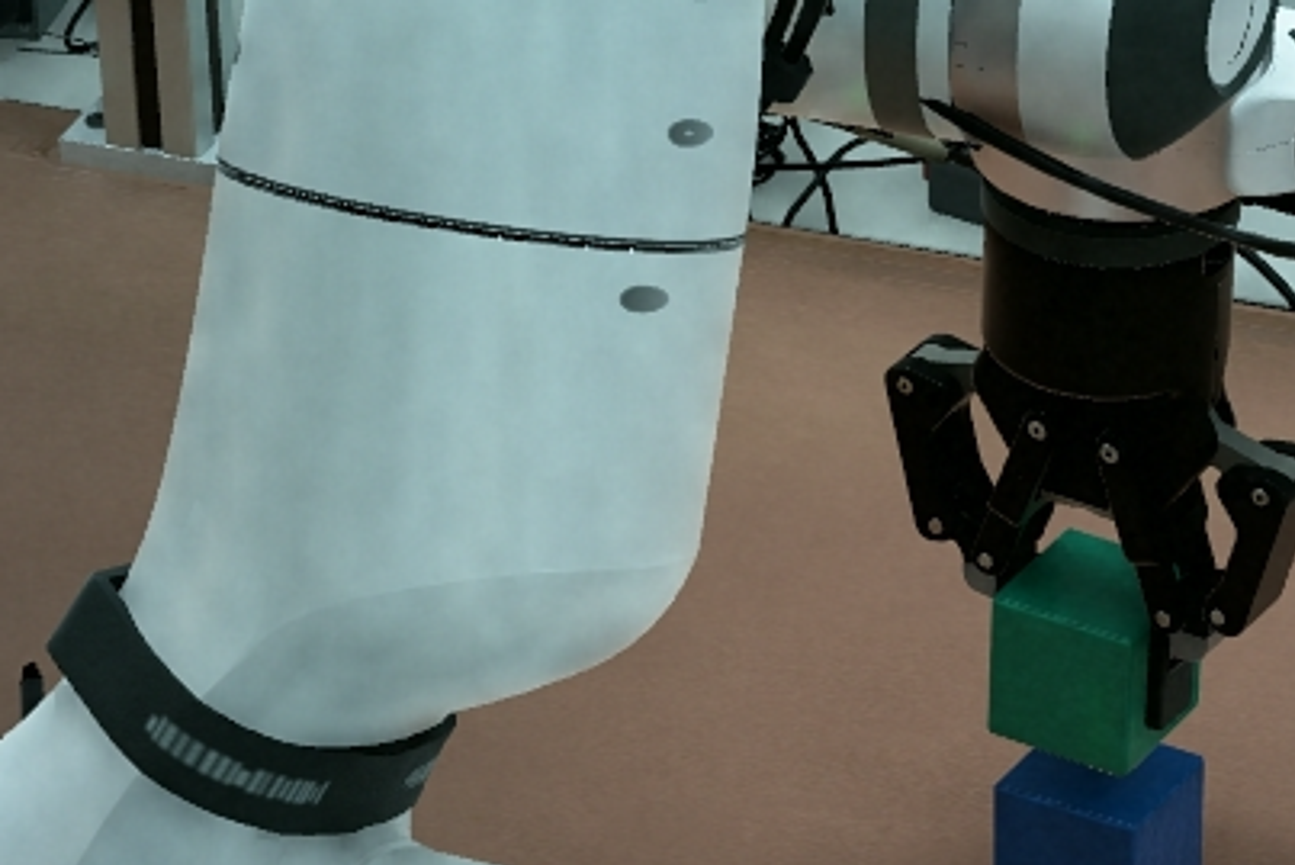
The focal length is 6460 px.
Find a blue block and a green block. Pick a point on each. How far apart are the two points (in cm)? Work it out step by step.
Blue block: at (1132, 856), depth ≈ 199.9 cm
Green block: at (1094, 692), depth ≈ 197.0 cm
Offset in the image plane ≈ 5.3 cm
Depth offset = 199.9 - 197.0 = 2.9 cm
Straight-line distance = √(offset in the image plane² + depth offset²) = √(5.3² + 2.9²) = 6.0 cm
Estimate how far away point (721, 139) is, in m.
1.31
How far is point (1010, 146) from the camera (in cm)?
175.6
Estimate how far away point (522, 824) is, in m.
2.08
